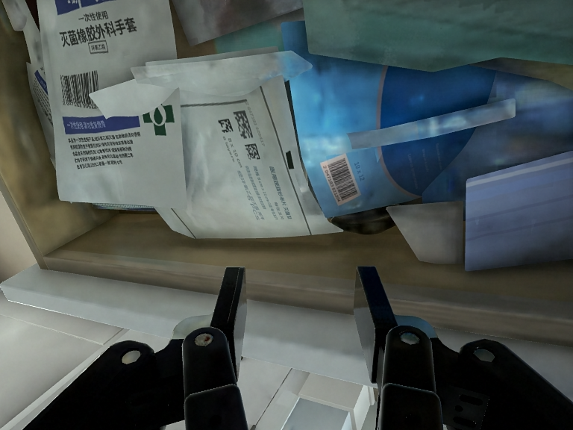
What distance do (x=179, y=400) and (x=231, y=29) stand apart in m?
0.208

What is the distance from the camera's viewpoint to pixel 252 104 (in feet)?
0.716

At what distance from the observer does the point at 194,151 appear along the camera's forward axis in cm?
24.7

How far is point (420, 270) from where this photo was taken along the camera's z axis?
0.720ft

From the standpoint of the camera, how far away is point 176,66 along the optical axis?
218 mm

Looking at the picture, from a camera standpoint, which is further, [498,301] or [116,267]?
[116,267]

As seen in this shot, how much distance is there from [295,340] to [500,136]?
0.146 metres

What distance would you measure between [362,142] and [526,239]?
0.094m

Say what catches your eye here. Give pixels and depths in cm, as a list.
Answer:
- white packet (222,189): 25.5 cm

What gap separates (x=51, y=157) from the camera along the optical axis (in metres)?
0.362

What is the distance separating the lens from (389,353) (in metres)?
0.104

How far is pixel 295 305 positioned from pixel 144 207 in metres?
0.182

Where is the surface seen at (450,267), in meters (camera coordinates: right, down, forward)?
(0.089, 0.029, 0.216)

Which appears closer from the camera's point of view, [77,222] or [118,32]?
[118,32]

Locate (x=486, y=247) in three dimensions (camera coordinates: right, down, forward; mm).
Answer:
(101, 16, 201)

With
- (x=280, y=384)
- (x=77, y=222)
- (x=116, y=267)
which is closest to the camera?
(x=116, y=267)

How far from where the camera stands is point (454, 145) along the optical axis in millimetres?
205

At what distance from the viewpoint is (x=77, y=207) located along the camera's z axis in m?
0.386
